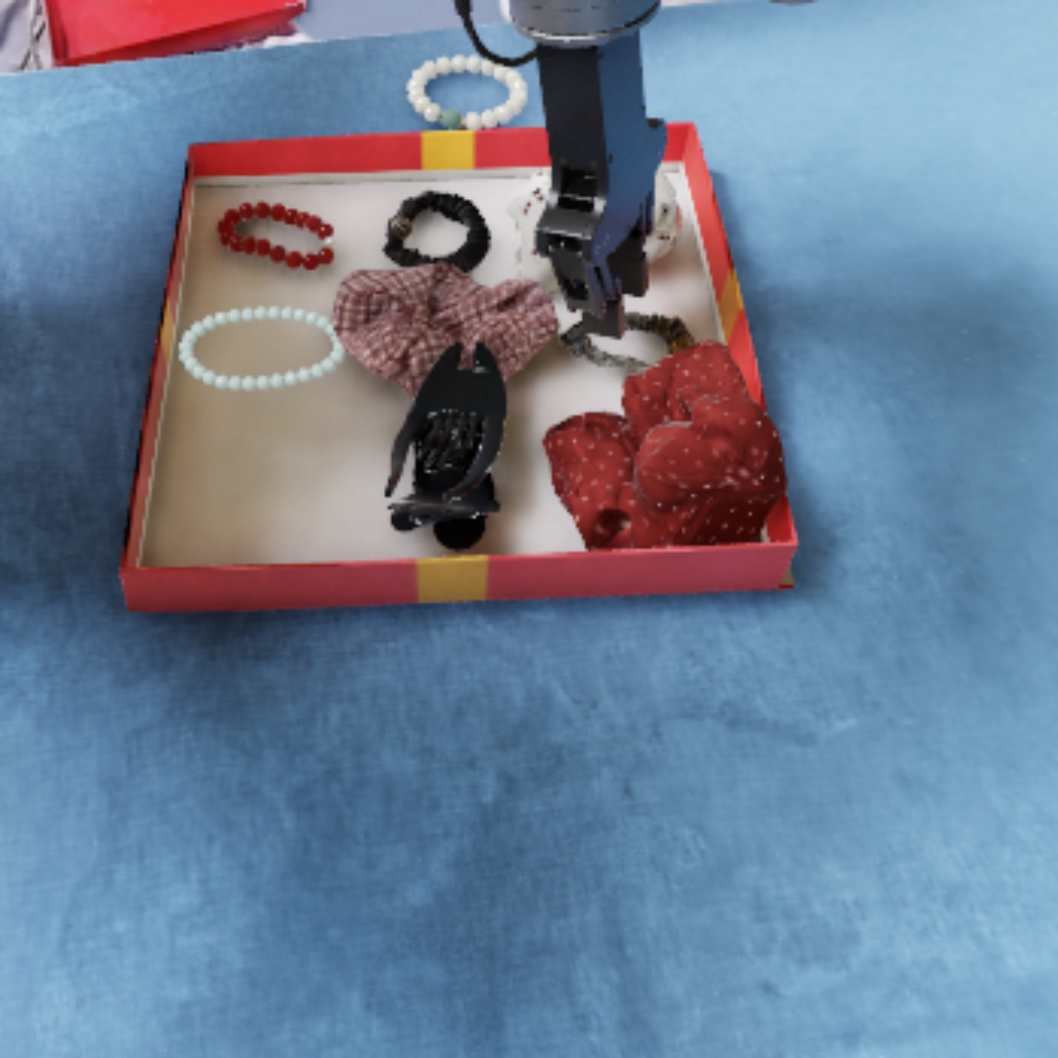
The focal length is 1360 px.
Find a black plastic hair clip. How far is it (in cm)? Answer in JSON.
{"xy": [465, 510], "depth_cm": 53.1}
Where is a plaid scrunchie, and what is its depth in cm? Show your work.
Location: (365, 319)
Edges: (339, 339), (557, 316)
Span in the image = √((557 - 339)² + (339 - 316)²) = 219 px
Real span ≈ 10.1 cm
Distance from the camera = focal length × real span / span in the image = 1360 × 10.1 / 219 = 62.7 cm
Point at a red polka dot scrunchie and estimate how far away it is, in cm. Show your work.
Location: (707, 435)
Edges: (576, 524), (766, 415)
Span in the image = √((766 - 576)² + (524 - 415)²) = 219 px
Real span ≈ 8.7 cm
Distance from the camera = focal length × real span / span in the image = 1360 × 8.7 / 219 = 54.0 cm
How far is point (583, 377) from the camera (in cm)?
62.5
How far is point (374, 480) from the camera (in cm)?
58.3
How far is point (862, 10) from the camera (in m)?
0.844
